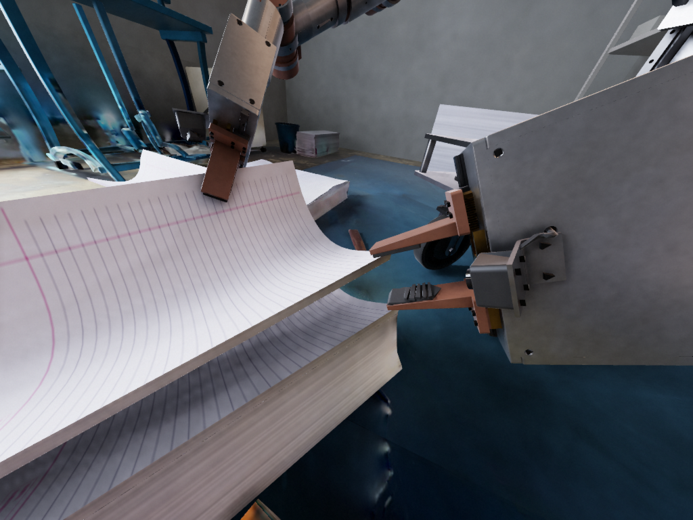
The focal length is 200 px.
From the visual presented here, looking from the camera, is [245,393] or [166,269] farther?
[166,269]

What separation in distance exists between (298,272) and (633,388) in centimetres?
72.9

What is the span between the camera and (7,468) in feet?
0.28

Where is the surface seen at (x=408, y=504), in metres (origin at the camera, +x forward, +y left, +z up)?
(0.261, -0.080, -0.316)

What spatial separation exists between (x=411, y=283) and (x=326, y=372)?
490mm

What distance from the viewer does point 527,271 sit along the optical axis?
0.11m

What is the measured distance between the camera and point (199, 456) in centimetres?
12.9

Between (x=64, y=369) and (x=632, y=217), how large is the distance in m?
0.35

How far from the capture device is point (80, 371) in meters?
0.14

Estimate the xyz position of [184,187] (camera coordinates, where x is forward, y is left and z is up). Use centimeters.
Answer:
(22.9, 18.4, 8.2)

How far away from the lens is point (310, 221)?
0.30 m

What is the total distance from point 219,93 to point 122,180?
121.1 cm

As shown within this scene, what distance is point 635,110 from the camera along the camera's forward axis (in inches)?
3.35

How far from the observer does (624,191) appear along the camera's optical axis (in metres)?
0.09

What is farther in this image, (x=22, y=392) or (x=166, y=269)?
(x=166, y=269)

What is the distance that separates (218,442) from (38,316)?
0.18 meters

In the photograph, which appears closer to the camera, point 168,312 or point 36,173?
point 168,312

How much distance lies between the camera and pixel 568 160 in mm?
97

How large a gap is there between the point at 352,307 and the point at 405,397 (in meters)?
0.23

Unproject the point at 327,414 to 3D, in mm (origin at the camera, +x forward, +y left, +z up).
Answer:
(194, 19, -148)

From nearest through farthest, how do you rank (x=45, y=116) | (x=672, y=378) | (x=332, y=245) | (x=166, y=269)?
(x=166, y=269) < (x=332, y=245) < (x=672, y=378) < (x=45, y=116)

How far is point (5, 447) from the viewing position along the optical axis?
0.299 ft

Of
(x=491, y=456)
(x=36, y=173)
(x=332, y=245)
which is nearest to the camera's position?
(x=332, y=245)
